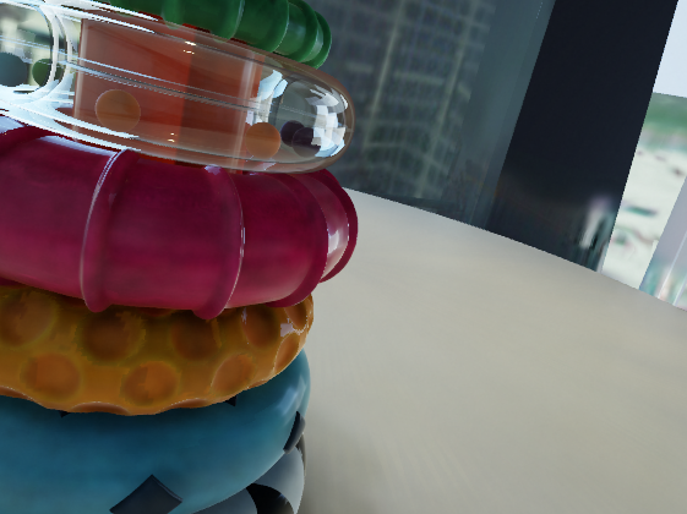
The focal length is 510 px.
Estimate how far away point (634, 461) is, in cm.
22.9
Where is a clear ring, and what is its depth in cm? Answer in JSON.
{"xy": [26, 78], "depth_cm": 7.4}
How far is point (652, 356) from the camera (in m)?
0.387
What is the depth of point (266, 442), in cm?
11.0
